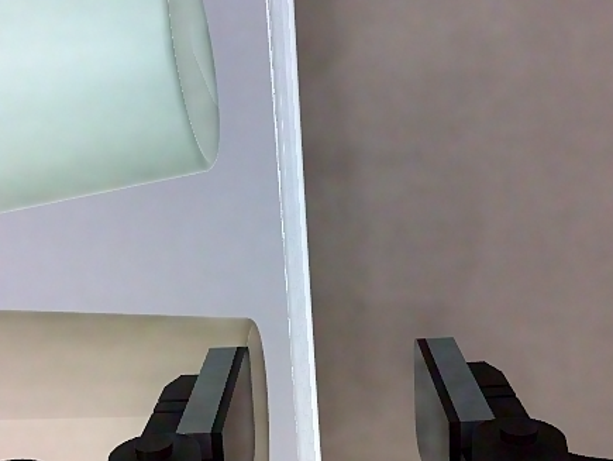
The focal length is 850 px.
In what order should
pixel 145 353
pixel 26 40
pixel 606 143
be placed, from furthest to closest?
pixel 606 143, pixel 145 353, pixel 26 40

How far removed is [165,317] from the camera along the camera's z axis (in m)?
0.236

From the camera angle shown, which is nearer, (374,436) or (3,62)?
(3,62)

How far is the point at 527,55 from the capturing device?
0.830 ft

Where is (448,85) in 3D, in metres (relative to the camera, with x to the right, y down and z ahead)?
(0.043, -0.044, 0.257)

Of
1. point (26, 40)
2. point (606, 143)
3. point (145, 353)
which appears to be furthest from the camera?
point (606, 143)

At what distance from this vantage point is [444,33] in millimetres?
255

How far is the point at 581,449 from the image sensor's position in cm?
26.3

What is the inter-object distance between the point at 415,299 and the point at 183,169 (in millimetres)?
87

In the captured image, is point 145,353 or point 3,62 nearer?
point 3,62

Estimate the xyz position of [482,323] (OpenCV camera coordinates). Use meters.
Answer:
(0.055, 0.029, 0.263)

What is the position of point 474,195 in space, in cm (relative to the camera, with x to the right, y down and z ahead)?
(5.1, -1.1, 25.9)

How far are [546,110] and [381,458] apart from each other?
120mm

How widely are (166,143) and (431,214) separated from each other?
9.1 centimetres

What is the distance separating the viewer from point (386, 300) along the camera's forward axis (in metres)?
0.266

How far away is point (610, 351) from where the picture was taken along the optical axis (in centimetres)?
25.8

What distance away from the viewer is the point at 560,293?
10.18 inches

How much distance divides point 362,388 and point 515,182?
0.263 feet

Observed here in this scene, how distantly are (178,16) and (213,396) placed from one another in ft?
0.384

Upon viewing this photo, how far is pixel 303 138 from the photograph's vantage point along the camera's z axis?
0.264 meters

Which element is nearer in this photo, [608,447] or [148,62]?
[148,62]

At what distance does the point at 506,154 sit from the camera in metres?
0.257

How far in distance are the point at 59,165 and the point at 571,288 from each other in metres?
0.154
